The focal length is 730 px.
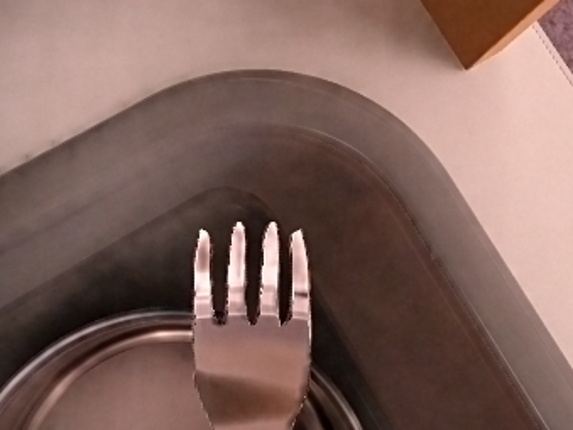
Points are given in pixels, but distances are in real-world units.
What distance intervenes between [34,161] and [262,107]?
0.045 metres

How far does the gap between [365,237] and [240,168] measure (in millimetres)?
36

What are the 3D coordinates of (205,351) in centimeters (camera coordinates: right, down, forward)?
(-1.8, 2.9, 15.9)

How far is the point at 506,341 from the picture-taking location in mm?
139

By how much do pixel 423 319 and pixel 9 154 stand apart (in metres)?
0.091

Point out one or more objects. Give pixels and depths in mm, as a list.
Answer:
- fork (240, 393): 157 mm

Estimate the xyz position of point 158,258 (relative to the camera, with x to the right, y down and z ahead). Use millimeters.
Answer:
(-36, 12, 204)

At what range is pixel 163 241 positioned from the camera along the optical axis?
0.204 metres

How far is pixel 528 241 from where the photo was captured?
0.147 meters

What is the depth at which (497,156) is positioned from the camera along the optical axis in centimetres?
14.8

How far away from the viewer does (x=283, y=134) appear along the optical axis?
0.142 meters

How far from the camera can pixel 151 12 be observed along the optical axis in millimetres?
145

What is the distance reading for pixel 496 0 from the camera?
0.123m

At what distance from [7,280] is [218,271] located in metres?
0.060

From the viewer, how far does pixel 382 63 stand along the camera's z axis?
0.485 ft
